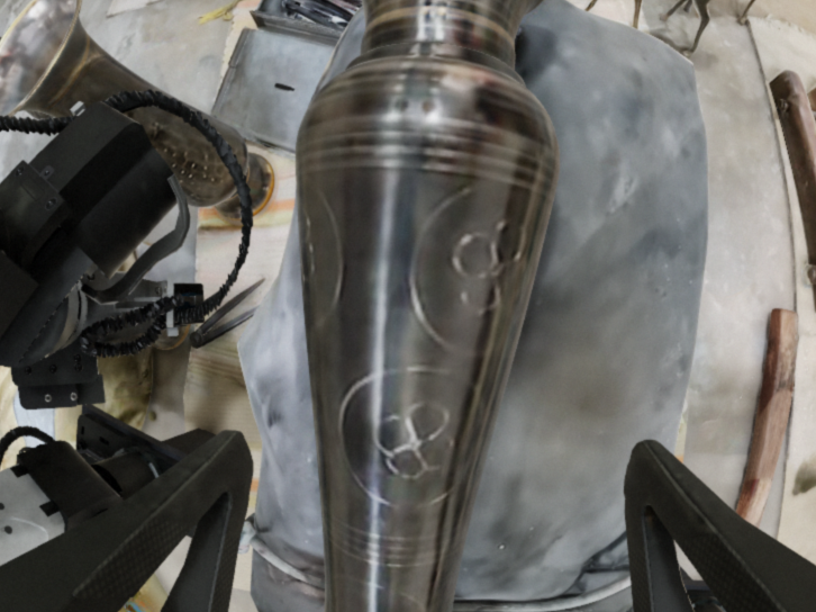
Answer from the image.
> Which side would I find the point at (579,417) on relative to my fingers, left or right?
right
> If you want to line up with the point at (569,322), is it a left or a right move?
right
> Does the direction the gripper faces take it within 1 cm of the point at (355,357)? (yes/no)
No
